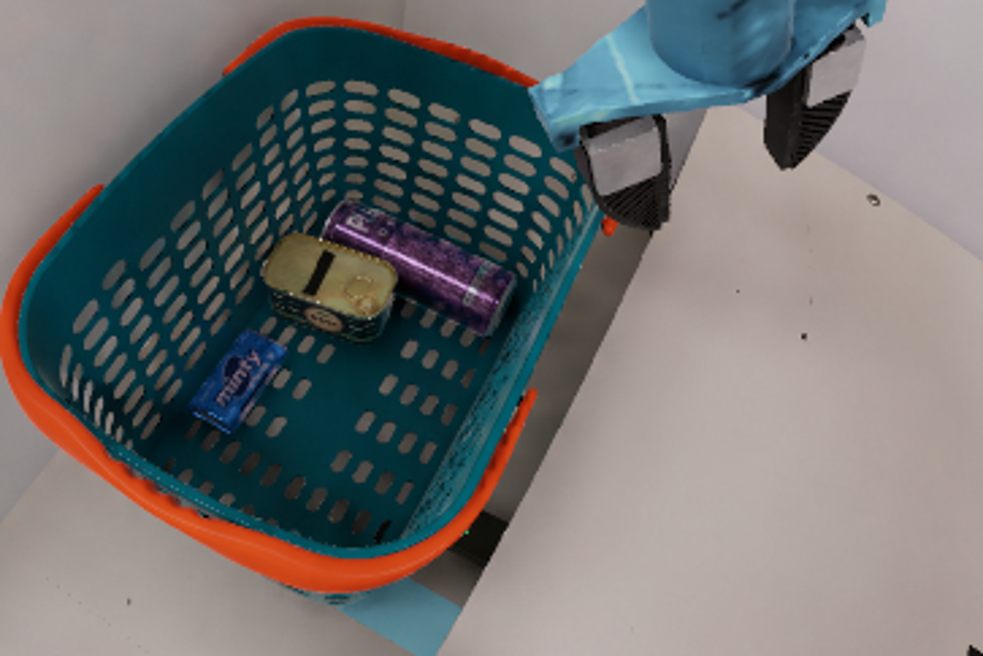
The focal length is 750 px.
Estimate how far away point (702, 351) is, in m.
0.45
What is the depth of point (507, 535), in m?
0.38
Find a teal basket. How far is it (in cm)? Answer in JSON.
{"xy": [33, 367], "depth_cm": 35.1}
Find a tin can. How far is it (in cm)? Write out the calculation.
Pixel: (358, 288)
Edges: (263, 267), (389, 309)
Size in pixels = √((389 - 263)² + (309 - 267)²) = 133 px
Actual size ≈ 10.4 cm
Depth = focal length · actual size / size in pixels = 750 · 10.4 / 133 = 58.6 cm
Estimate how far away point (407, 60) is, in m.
0.52
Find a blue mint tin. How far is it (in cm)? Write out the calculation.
Pixel: (231, 378)
Edges: (208, 422), (267, 338)
Size in pixels = √((267 - 208)² + (422 - 338)²) = 103 px
Actual size ≈ 8.0 cm
Depth = focal length · actual size / size in pixels = 750 · 8.0 / 103 = 58.3 cm
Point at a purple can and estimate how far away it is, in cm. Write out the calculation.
Pixel: (453, 299)
Edges: (327, 220), (505, 309)
Size in pixels = √((505 - 327)² + (309 - 220)²) = 199 px
Actual size ≈ 15.9 cm
Depth = focal length · actual size / size in pixels = 750 · 15.9 / 199 = 59.9 cm
